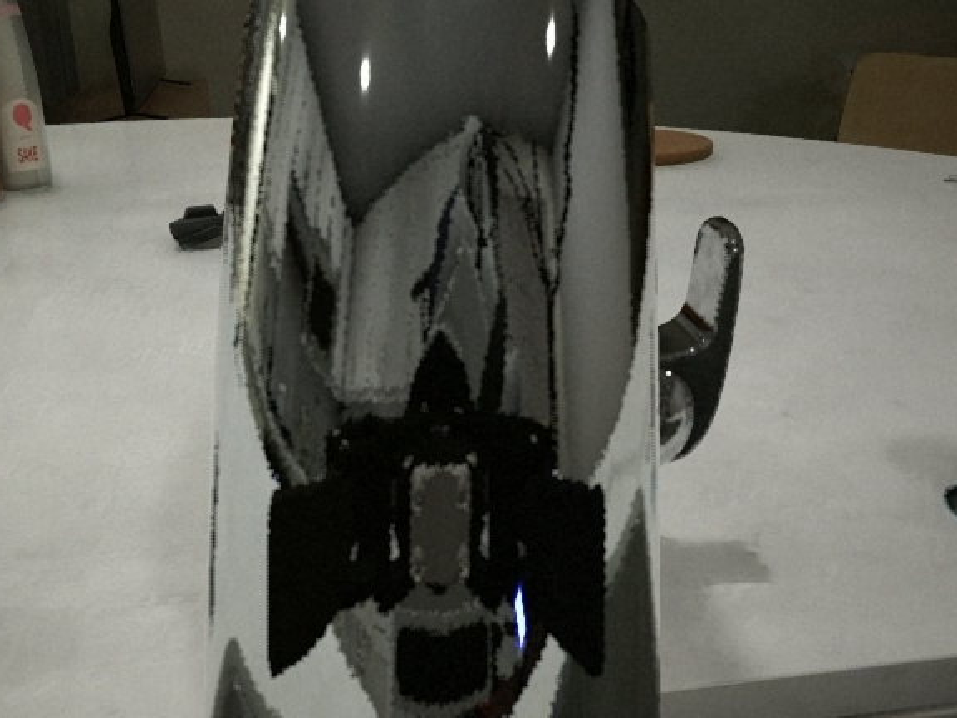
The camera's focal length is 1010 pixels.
Only counting the approach direction, the faucet handle @ 683,404 is forward of the fingertip plane by 227 mm.
Distance from the claw tips to the spot at 105,494 is estimated at 354 mm.
In the photo, the faucet handle @ 683,404 is found to the right of the gripper.
